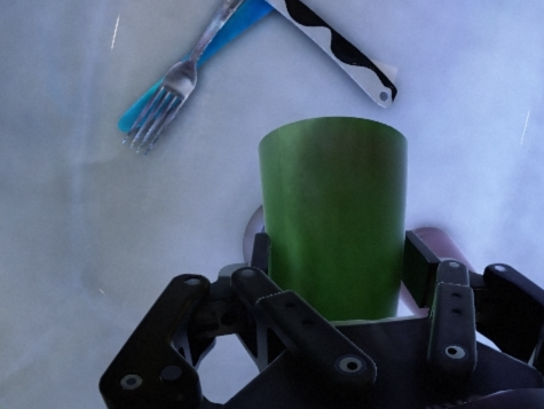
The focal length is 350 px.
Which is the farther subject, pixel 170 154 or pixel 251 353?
pixel 170 154

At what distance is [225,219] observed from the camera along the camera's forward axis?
29.7 centimetres

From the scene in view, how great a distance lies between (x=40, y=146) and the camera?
8.51 inches

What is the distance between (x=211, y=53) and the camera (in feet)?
0.819

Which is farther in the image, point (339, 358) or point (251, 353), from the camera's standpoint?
point (251, 353)

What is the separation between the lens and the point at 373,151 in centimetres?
13.8

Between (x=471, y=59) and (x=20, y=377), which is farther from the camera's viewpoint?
(x=471, y=59)

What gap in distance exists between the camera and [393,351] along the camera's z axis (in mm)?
81

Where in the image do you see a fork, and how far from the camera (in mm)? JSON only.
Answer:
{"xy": [182, 71], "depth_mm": 252}

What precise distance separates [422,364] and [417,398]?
0.012 metres

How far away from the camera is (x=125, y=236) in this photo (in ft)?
0.978

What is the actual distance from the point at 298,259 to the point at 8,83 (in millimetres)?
203

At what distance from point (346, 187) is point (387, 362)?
0.240 feet

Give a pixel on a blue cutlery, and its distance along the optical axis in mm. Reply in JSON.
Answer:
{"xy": [229, 29], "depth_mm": 243}

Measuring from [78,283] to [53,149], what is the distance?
13.3 centimetres

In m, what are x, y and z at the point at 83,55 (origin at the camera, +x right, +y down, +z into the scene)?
(-0.149, -0.116, 0.231)

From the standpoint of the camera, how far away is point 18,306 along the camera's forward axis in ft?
0.720

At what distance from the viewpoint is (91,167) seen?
275mm

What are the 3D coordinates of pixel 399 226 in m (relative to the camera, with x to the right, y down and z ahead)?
(0.054, 0.009, 0.142)
